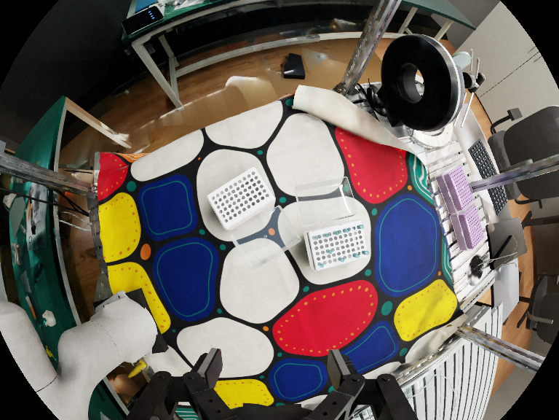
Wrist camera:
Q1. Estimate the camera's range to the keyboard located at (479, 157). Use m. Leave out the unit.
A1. 0.50

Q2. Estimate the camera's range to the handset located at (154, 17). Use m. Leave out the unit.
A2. 0.53

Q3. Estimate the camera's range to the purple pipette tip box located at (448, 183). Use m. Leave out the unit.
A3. 0.44

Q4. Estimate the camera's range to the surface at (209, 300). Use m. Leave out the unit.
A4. 0.44

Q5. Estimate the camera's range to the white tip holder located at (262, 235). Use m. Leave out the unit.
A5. 0.45

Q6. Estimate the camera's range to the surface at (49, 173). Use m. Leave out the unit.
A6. 0.27

